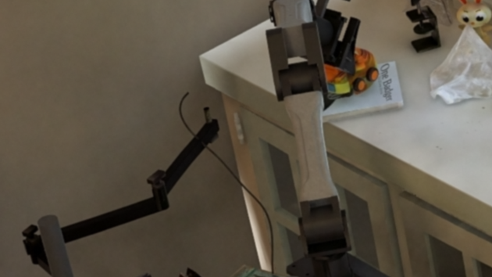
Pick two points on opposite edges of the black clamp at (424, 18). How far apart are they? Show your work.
Actual span ≈ 5.1 cm
Edges: (411, 21), (436, 17)
Span in pixels = √((436 - 411)² + (21 - 17)²) = 25 px
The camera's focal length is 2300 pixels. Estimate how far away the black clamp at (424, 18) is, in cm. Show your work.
Distance from the camera = focal length · actual span / span in pixels = 2300 · 5.1 / 25 = 469.2 cm
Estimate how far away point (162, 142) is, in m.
4.746
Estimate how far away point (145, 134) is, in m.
4.713
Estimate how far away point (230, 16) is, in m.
4.752
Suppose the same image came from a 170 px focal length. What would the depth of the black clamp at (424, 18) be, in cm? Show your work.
Distance from the camera = focal length · actual span / span in pixels = 170 · 5.1 / 25 = 34.7 cm
